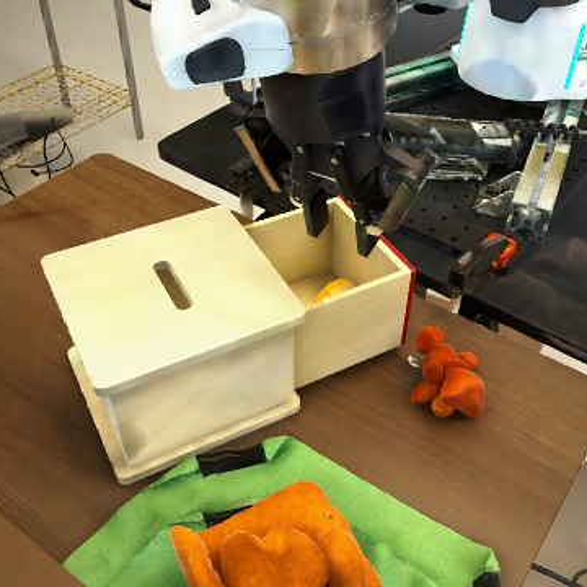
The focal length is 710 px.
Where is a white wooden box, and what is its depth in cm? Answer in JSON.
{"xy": [160, 395], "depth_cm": 48.3}
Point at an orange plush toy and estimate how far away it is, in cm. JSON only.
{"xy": [449, 382], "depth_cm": 54.8}
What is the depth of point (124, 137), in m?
2.250
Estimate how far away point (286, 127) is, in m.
0.415
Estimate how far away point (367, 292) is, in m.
0.546
